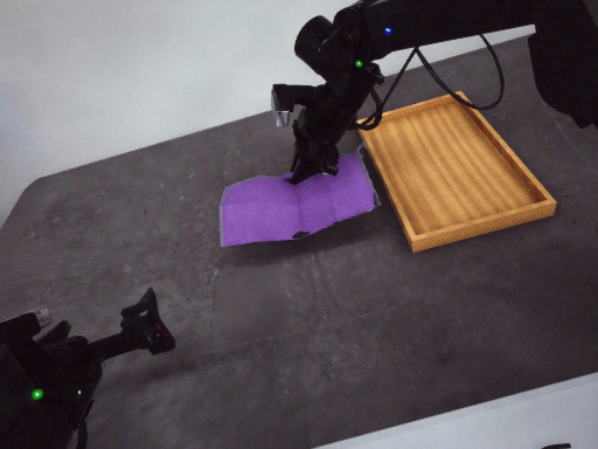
[request] depth from camera for the wooden tray wall at x=499, y=221
Answer in mm.
[reply] From the lens, the wooden tray wall at x=499, y=221 is about 610 millimetres away.
[request] Is the spot at pixel x=574, y=354 more distant from the camera than 200 millimetres? (Y/N)
[reply] Y
[request] Report the depth value at the spot at pixel x=418, y=319. Answer in mm.
[reply] The photo places the spot at pixel x=418, y=319 at a depth of 556 millimetres.
[request] Distance of the spot at pixel x=171, y=249 from the lens? Answer in mm.
[reply] The distance from the camera to the spot at pixel x=171, y=249 is 752 millimetres.
[request] Estimate the distance from the camera to the spot at pixel x=346, y=303. Answer in mm.
[reply] The range from the camera to the spot at pixel x=346, y=303 is 597 millimetres.
[request] Does the spot at pixel x=398, y=59 sit beyond the 700 millimetres mark from the camera? (Y/N)
[reply] Y
